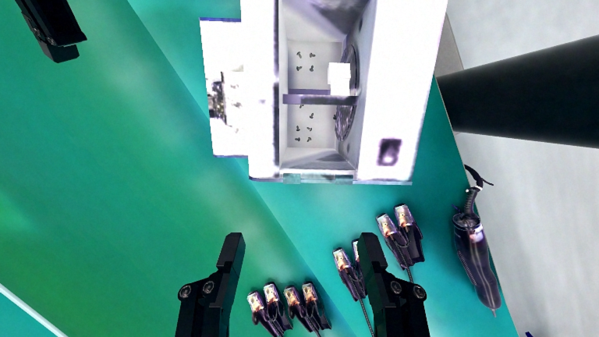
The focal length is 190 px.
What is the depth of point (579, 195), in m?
1.129
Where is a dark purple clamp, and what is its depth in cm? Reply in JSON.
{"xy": [409, 254], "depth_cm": 31.7}
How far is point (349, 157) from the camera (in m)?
0.155
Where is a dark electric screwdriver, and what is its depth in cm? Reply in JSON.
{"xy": [480, 268], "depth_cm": 30.8}
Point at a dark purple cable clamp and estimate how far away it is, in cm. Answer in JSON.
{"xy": [261, 308], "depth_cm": 36.1}
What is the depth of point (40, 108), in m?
0.271
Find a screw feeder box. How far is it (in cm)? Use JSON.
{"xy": [372, 90], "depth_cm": 11.8}
